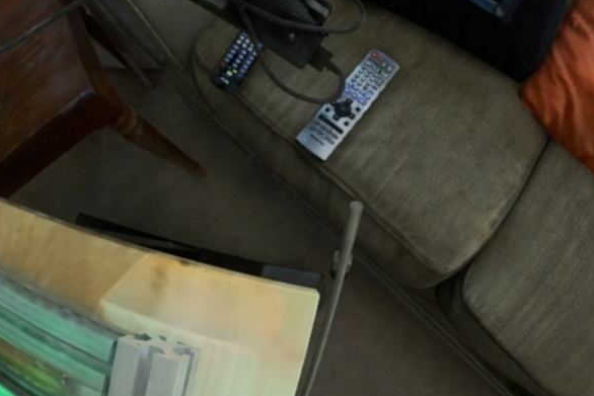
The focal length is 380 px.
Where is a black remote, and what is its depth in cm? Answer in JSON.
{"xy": [220, 75], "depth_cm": 54.5}
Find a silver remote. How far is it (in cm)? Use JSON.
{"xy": [329, 128], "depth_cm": 49.9}
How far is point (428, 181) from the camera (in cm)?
46.5
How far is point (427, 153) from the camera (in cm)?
47.4
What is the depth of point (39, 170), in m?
0.561
